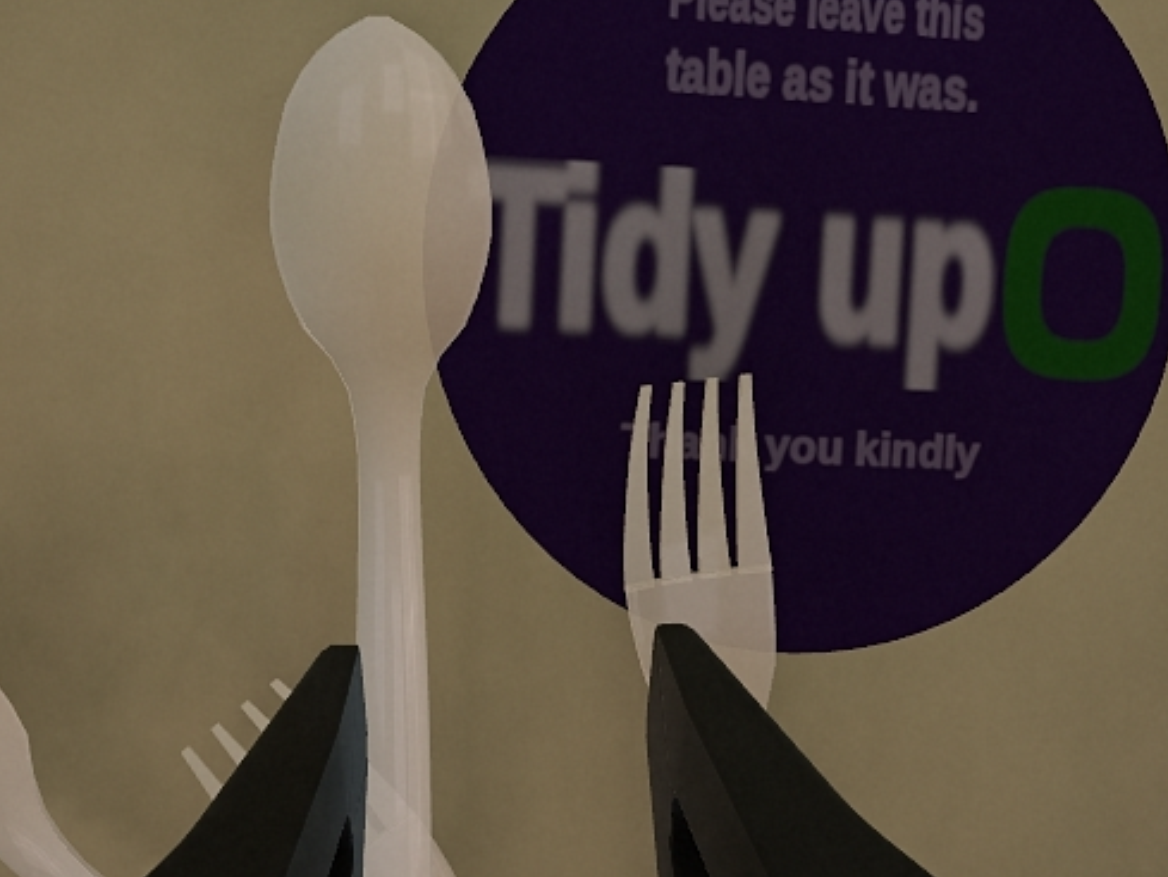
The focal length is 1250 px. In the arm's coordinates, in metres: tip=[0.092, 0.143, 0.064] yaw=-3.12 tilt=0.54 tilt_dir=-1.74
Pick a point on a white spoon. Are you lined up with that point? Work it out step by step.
White spoon: pixel (371, 235)
Spot straight below the gripper: (441, 554)
Error right in the image ≈ -0.009 m
Error up in the image ≈ 0.047 m
Image right, in the arm's axes = (cos(yaw), sin(yaw)) = (cos(-3.12), sin(-3.12)) = (-1.000, -0.022)
Image up, in the arm's axes = (-sin(yaw), cos(yaw)) = (0.022, -1.000)
Move = error right × image right + error up × image up = -0.009 × (-1.000, -0.022) + 0.047 × (0.022, -1.000) = (0.010, -0.047) m
Goal = tip + move = (0.092, 0.143) + (0.010, -0.047) = (0.102, 0.096) m
Distance to move = √(0.010² + (-0.047)²) = 0.048 m
Lined up (within 0.02 m)? 0.048 ≥ 0.02, so no
